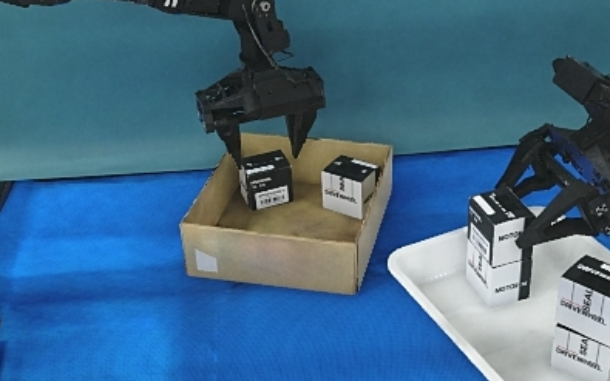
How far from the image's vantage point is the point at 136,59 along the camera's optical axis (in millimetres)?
1243

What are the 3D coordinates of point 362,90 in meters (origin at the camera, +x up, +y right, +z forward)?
(0.135, 0.077, 1.283)

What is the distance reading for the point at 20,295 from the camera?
1104 millimetres

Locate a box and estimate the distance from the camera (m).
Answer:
(269, 179), 1.205 m

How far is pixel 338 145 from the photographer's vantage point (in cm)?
122.6

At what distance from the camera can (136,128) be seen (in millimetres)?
1291

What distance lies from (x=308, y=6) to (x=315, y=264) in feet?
1.164

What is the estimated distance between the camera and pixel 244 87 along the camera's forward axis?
3.650ft

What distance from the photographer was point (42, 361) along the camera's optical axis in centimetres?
100.6

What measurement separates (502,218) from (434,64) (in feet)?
1.137

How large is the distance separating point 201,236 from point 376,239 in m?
0.219

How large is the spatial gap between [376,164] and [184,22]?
306 millimetres

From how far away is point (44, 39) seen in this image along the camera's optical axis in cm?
122.3

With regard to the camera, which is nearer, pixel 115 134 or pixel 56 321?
pixel 56 321

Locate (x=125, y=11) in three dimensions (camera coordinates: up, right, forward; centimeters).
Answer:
(22.8, -22.8, 120.7)

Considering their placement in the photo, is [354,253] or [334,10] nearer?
[354,253]

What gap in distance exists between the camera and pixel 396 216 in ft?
3.937
